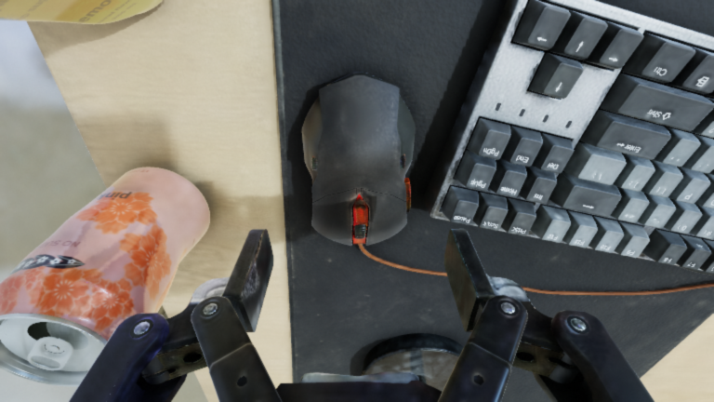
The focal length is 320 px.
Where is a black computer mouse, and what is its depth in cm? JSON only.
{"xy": [379, 139], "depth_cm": 16.7}
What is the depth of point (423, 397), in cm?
8.0
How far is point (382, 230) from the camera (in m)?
0.214
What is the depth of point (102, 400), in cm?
7.7
